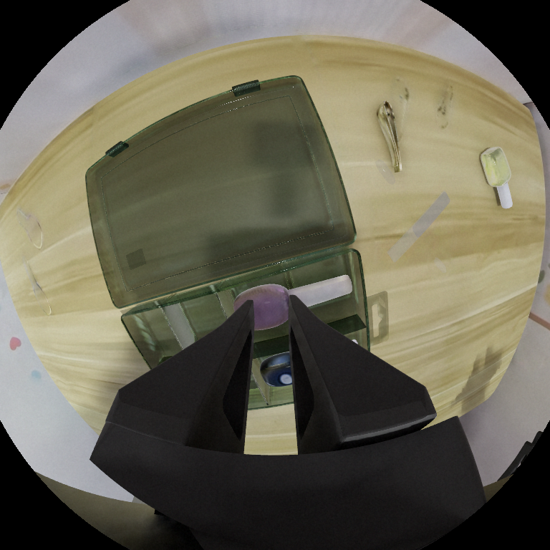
Input: what depth is the translucent nail file at (442,203) at
Output: 141 millimeters
Input: Who is nearer to the camera, the yellow-green nail polish bottle at (491,167) or the spot at (306,383)?
Output: the spot at (306,383)
Input: Camera-to-spot at (264,372) range?
Output: 172 millimeters
Input: Okay, the spot at (258,503) versus the spot at (238,323): which one's closer to the camera?
Output: the spot at (258,503)
Input: How far away does the spot at (244,388) sit from the point where this was shot?
Output: 78 millimeters
Input: From this vantage point, how far off is the spot at (235,450)?
Output: 54 millimeters
Input: How far away from the viewer does the spot at (319,286) sit?
Output: 152 millimeters
